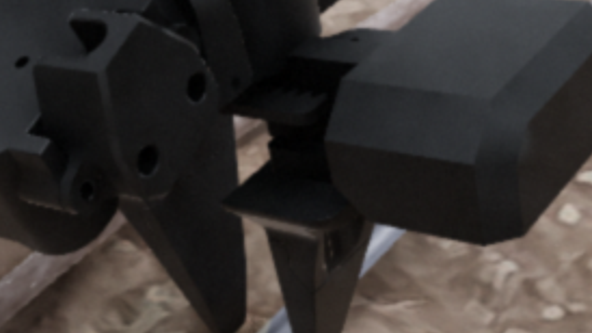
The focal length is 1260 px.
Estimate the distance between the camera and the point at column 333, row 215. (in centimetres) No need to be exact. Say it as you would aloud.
twenty-seven centimetres

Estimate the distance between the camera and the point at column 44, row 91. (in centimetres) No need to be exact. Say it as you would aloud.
twenty-three centimetres

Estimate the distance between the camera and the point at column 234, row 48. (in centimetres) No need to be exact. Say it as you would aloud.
twenty-seven centimetres

